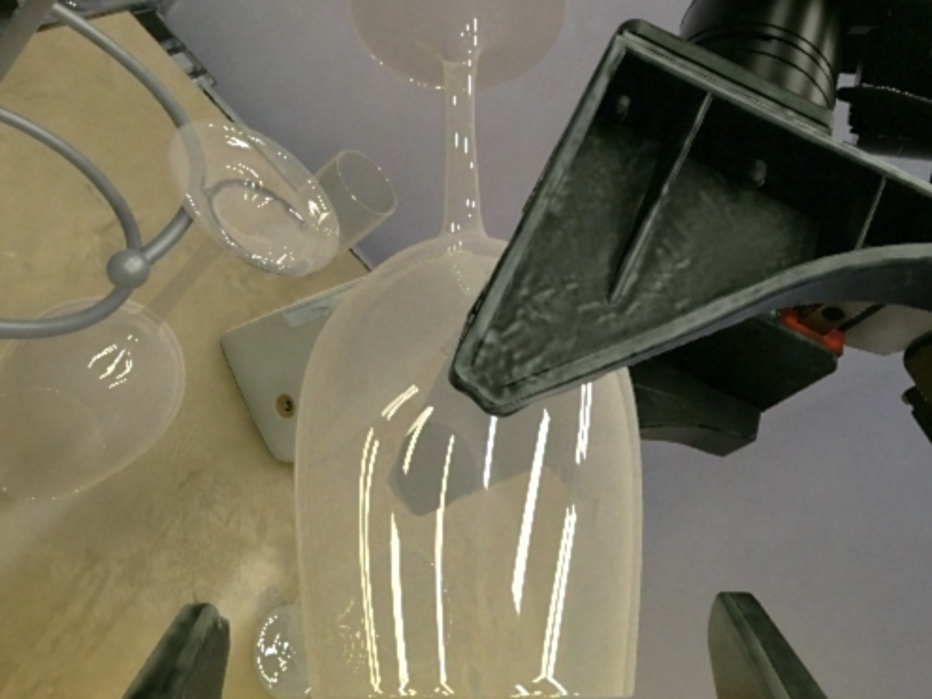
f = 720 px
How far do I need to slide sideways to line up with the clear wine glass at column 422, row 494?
0.3 inches to the left
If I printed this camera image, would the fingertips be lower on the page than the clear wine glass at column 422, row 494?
yes
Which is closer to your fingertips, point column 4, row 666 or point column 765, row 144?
point column 765, row 144
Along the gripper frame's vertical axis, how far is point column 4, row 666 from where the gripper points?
7.5 inches down
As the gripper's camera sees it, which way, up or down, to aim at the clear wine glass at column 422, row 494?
up
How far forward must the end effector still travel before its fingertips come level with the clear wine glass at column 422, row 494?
0.2 inches
